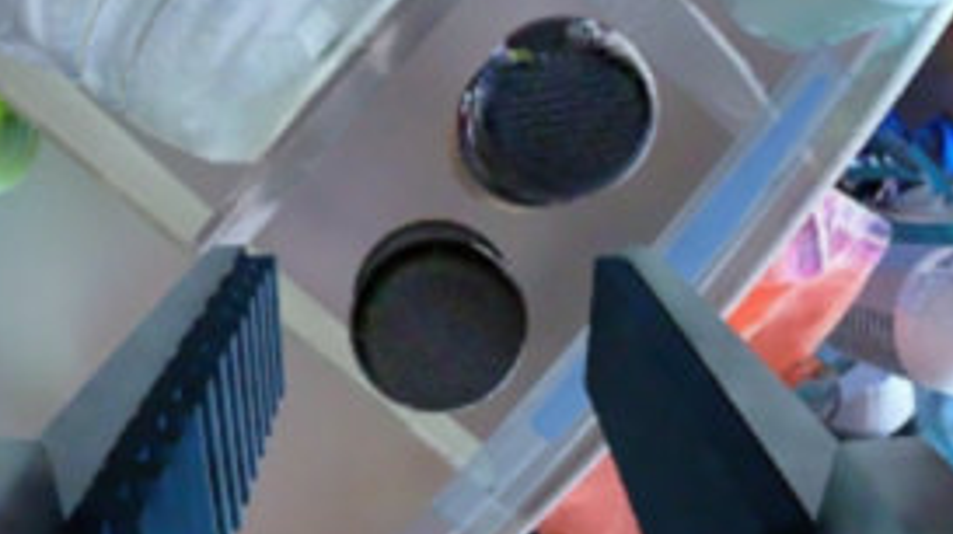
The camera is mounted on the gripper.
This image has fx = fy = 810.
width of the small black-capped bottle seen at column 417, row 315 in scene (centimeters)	2.0
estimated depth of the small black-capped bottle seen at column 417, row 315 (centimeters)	8.9
